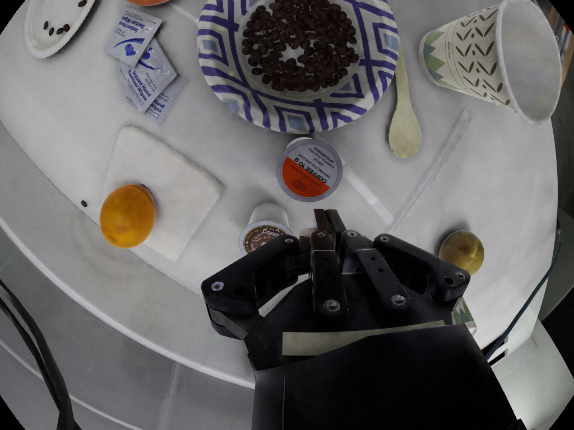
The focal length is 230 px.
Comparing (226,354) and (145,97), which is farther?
(226,354)

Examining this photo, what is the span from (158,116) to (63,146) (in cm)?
15.5

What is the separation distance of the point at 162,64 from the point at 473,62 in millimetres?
240

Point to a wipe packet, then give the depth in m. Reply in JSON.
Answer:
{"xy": [148, 67], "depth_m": 0.153}

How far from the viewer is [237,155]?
209 mm

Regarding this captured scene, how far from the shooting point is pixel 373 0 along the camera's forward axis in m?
0.112

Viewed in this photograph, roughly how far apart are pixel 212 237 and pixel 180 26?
221mm

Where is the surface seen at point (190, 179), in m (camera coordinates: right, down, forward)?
(-0.096, -0.035, 0.216)

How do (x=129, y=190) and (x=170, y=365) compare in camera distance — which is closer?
(x=129, y=190)

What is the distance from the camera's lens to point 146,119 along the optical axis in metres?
0.184

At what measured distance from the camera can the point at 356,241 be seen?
120 millimetres

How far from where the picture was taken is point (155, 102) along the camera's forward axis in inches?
6.89

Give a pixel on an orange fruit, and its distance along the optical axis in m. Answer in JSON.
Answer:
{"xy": [134, 215], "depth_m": 0.187}

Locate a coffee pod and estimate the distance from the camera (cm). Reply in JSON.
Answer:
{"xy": [299, 173], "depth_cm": 17.1}

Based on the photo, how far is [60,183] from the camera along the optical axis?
0.679ft

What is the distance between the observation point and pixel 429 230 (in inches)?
10.24

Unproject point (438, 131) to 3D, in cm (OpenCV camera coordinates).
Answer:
(15.8, -8.7, 19.7)

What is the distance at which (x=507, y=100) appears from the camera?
0.279ft

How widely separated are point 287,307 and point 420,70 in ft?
0.751

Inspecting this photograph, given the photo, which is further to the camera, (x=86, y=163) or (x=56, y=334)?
(x=86, y=163)

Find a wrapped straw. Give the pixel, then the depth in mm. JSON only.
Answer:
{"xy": [425, 182], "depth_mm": 223}
